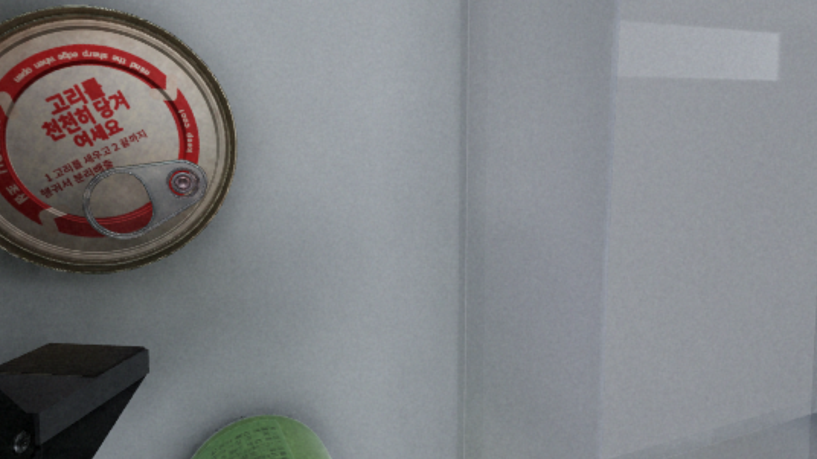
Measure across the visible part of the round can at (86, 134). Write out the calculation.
Real size ≈ 7.6 cm
Opposite edges: (86, 4), (86, 274)
Size in the image = 274 − 4 = 270 px
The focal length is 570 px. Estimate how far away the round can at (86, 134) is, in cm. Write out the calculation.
Depth = focal length × real size ÷ size in the image = 570 × 7.6 ÷ 270 = 16.0 cm
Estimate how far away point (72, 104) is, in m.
0.160
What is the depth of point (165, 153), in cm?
17.1
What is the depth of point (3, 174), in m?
0.154
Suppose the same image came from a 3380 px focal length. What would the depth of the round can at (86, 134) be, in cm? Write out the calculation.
Depth = focal length × real size ÷ size in the image = 3380 × 7.6 ÷ 270 = 95.1 cm
